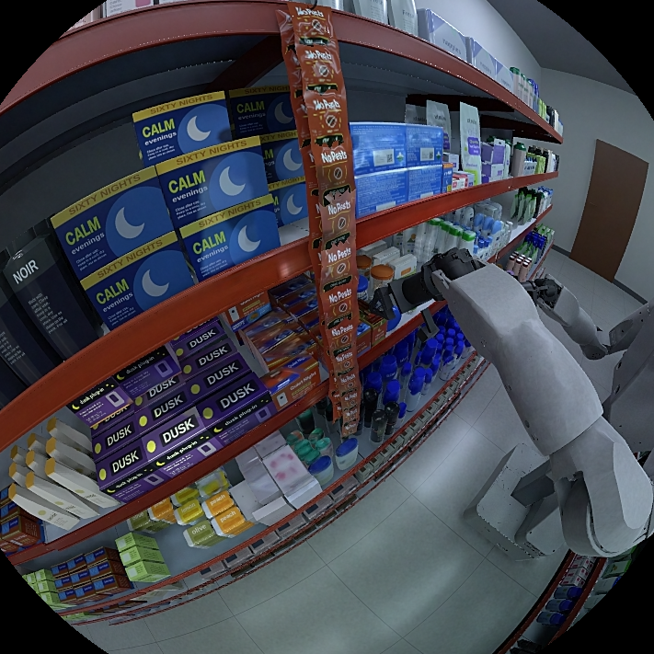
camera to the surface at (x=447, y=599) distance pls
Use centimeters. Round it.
75 cm
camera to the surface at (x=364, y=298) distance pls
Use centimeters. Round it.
71 cm
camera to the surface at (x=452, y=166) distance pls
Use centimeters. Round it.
47 cm
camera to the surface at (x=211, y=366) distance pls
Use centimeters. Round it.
51 cm
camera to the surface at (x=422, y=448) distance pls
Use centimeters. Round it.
144 cm
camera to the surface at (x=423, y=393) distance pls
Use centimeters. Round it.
87 cm
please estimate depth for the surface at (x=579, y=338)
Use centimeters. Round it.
62 cm
